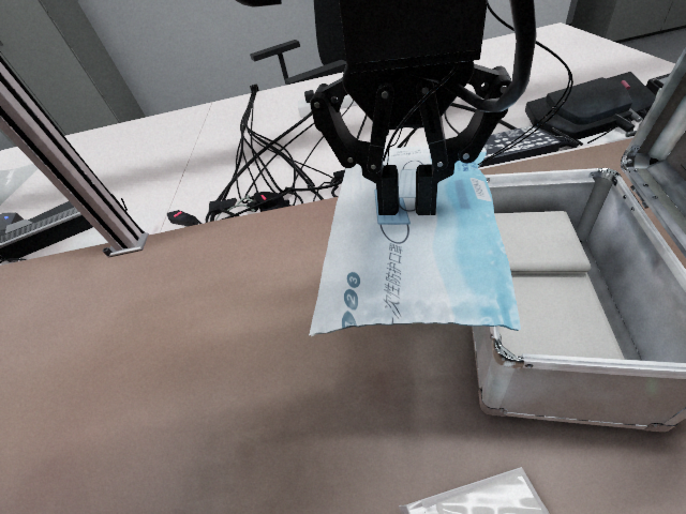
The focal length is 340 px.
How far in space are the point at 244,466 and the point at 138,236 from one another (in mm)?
495

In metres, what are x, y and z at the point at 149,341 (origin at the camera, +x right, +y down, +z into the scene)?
(-0.278, 0.121, 0.486)

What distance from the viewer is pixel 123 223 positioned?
0.62 m

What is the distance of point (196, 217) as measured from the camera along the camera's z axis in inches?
27.17

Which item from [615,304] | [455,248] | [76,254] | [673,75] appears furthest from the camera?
[76,254]

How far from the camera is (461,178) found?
32.0cm

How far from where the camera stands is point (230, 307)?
0.50 m

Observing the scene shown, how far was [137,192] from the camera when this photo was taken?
83.6cm

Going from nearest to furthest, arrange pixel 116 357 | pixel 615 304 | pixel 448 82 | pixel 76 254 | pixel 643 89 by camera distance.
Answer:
pixel 448 82, pixel 615 304, pixel 116 357, pixel 76 254, pixel 643 89

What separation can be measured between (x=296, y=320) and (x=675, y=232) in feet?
1.34

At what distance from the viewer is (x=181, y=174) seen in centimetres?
86.3

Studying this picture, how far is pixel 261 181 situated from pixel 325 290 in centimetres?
56.2

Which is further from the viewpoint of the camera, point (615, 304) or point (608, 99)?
point (608, 99)

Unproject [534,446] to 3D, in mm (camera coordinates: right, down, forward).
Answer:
(180, 178, 318)

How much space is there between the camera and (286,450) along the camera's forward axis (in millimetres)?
353

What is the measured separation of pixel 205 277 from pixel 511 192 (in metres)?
0.47

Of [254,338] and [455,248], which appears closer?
[455,248]

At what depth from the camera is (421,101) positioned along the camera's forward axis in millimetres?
202

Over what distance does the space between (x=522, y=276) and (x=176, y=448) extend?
42.8 cm

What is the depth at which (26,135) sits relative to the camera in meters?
0.48

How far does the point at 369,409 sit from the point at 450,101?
30.7 cm

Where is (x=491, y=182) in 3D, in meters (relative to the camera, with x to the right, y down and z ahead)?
(0.185, -0.093, 0.422)
